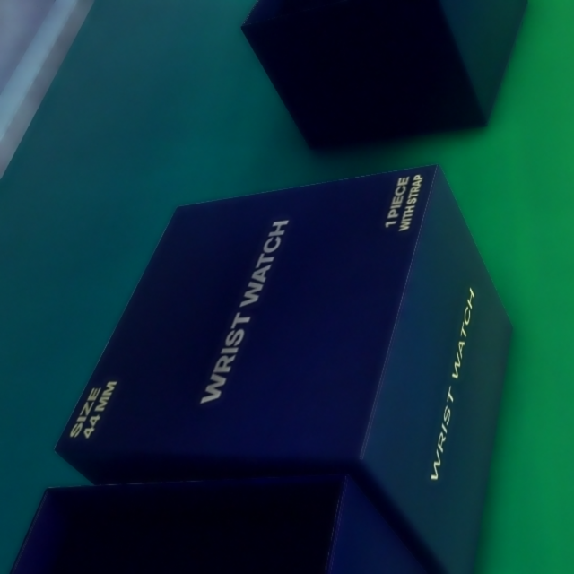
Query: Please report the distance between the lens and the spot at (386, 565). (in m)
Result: around 0.187 m
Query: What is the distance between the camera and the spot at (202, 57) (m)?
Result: around 0.522 m
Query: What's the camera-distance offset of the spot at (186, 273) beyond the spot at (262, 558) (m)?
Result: around 0.061 m
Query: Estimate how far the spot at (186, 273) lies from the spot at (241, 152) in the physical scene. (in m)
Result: around 0.188 m
